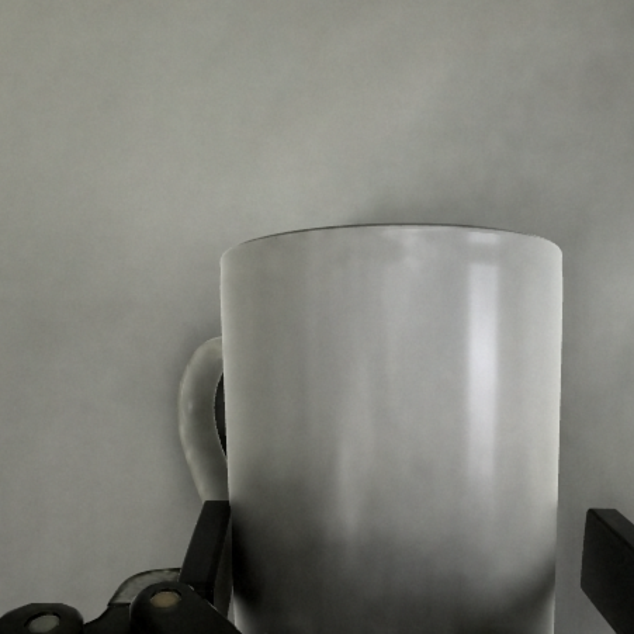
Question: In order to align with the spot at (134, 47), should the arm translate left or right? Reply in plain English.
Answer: Left for the spot at (134, 47).

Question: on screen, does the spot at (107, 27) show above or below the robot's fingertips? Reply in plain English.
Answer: The spot at (107, 27) appears above the robot's fingertips in the photo.

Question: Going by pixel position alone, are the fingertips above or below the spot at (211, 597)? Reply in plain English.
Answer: The fingertips appear above the spot at (211, 597) in the image.

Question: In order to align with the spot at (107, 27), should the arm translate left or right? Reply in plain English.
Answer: Left for the spot at (107, 27).

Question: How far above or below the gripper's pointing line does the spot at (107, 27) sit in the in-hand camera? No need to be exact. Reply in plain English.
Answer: Approximately 16 cm up.

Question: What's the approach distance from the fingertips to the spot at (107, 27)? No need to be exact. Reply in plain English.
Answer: It's 11 cm.

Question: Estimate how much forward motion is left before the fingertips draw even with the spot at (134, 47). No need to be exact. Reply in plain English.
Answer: Something like 10 cm.

